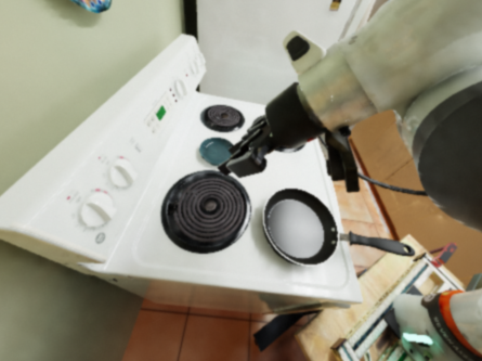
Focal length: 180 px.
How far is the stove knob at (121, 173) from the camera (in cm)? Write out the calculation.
Actual size ≈ 5.1 cm
Edge pixels: (115, 160), (127, 185)
Size in the image = √((127 - 115)² + (185 - 160)²) = 28 px
Distance = focal length · actual size / size in the image = 180 · 5.1 / 28 = 32.8 cm
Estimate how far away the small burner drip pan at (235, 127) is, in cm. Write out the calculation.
Actual size ≈ 19.1 cm
Edge pixels: (200, 118), (244, 118)
Size in the image = 244 - 200 = 44 px
Distance = focal length · actual size / size in the image = 180 · 19.1 / 44 = 78.1 cm
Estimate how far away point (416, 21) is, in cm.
13.7
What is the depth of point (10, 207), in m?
0.225
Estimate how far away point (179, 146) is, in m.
0.653
